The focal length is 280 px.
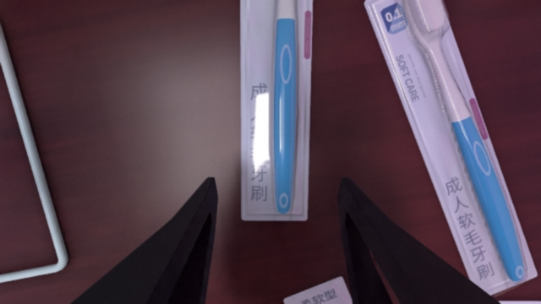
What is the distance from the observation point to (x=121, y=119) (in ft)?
0.539

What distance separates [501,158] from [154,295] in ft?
0.651

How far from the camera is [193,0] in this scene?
0.157 meters

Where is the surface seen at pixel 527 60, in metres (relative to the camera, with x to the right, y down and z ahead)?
(0.148, -0.053, 0.163)

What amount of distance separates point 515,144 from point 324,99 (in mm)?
118

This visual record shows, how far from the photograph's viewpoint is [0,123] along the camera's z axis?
16.4 cm

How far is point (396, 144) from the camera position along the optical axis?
6.61 inches

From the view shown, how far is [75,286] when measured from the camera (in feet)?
0.578

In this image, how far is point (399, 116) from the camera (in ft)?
0.545

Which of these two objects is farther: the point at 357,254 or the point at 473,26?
the point at 473,26

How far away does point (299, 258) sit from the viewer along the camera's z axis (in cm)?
17.6

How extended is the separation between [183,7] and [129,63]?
0.044 m

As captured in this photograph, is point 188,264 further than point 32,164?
No

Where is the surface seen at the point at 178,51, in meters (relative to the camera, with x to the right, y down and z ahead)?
(-0.052, -0.057, 0.160)

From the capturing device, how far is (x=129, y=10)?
15.7 cm

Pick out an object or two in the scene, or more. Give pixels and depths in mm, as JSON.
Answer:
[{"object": "white wire rack", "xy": [8, 69], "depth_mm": 156}, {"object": "blue toothbrush packet", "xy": [290, 31], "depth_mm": 149}]

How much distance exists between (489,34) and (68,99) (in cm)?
24.5
